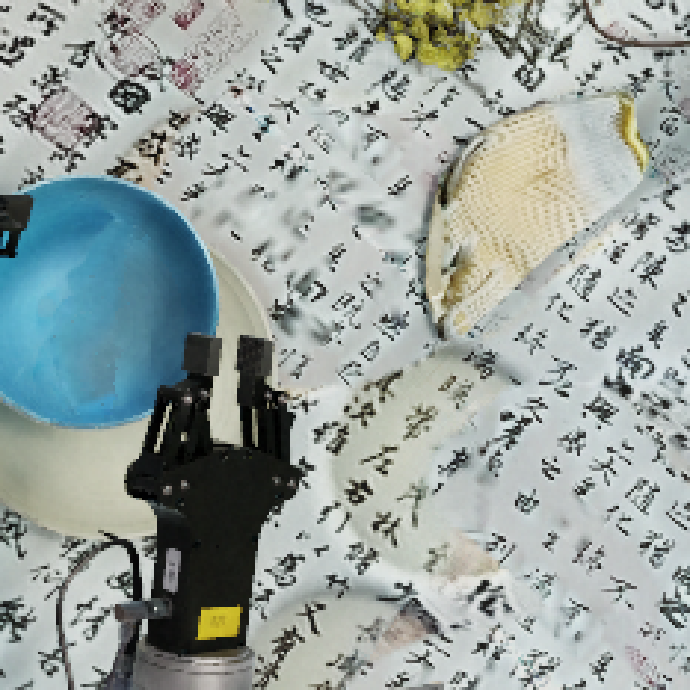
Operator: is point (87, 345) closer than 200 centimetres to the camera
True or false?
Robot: True
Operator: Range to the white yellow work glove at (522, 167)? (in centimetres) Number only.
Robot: 107.8
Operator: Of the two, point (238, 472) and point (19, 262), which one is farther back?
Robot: point (19, 262)
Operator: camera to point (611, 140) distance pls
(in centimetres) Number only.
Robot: 108.2
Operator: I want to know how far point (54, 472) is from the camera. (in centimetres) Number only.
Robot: 99.7
